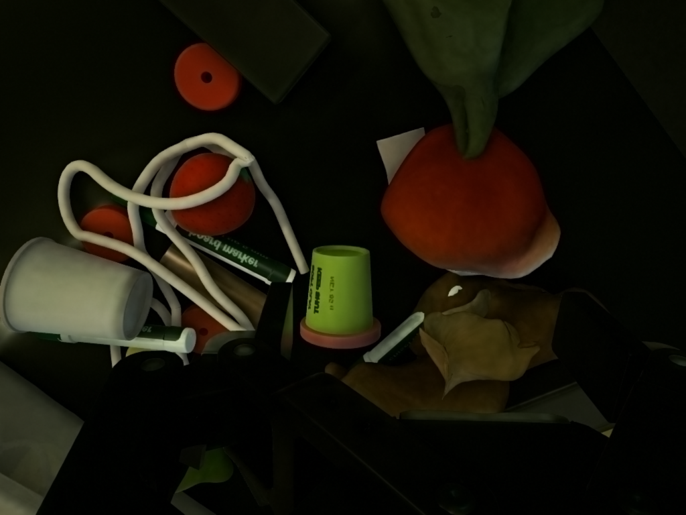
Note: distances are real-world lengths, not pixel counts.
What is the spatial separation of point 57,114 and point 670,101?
1123 millimetres

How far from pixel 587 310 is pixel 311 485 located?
0.307 ft

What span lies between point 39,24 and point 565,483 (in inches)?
13.00

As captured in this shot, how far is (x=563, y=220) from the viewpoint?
12.70 inches

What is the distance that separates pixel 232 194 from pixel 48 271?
114 millimetres

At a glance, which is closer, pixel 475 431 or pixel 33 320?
pixel 475 431

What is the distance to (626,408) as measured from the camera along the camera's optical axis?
0.293 ft

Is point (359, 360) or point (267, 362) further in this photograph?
point (359, 360)

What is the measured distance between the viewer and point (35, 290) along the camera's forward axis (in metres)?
0.273

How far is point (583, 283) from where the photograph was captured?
33.9 centimetres

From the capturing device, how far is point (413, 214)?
10.48 inches

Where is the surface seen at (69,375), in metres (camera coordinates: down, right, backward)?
(0.085, -0.199, -0.357)

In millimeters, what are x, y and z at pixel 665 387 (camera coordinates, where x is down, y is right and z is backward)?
(27, 67, -102)

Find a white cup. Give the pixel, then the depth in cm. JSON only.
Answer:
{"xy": [35, 295], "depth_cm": 27.3}

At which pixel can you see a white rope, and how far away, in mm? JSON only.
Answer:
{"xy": [161, 273], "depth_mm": 295}

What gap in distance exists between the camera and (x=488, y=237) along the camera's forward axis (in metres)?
0.259

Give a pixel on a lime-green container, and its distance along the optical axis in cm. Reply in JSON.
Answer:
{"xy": [329, 273], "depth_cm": 29.2}

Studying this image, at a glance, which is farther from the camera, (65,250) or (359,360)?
(359,360)

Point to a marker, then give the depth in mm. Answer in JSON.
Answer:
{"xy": [381, 353], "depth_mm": 338}

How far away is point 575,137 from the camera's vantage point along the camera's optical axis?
0.303 metres

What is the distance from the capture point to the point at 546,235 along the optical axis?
27.9 centimetres
